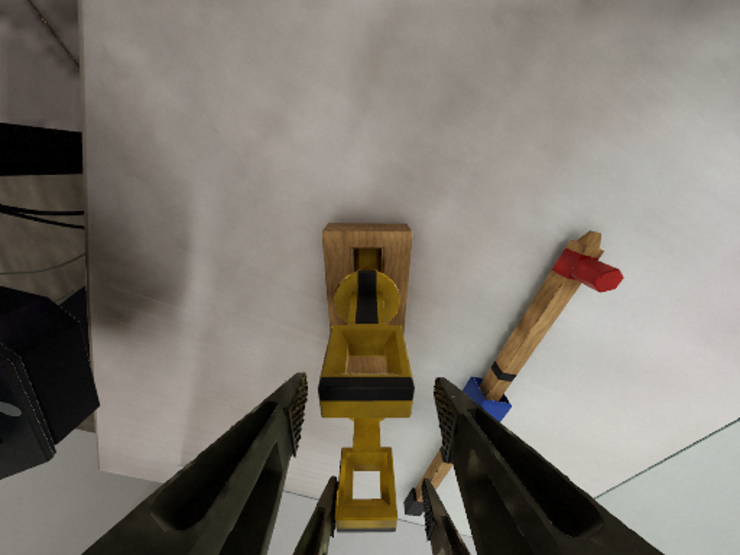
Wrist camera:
Which way should the end effector shift to line up with the bar at [506, 364], left or right?
=> right
Side offset from my fingertips to the spot at [421, 179]? Give it in centimetres.
=> right: 3.7 cm
Report the horizontal and vertical correction that brings the gripper in line with the pin. Give it in centimetres.
=> right: 15.3 cm, up: 2.1 cm
Current distance from fingertips to the yellow support at [367, 292]? Give it in centimetres.
=> 5.9 cm
Along the tool's pointing axis, how far past the tip is the spot at [584, 450]? Give it in centimetres.
=> 12.4 cm
how far left right up down to get on the spot at [584, 450]
Give it in centimetres.
=> right: 30.0 cm, down: 26.7 cm
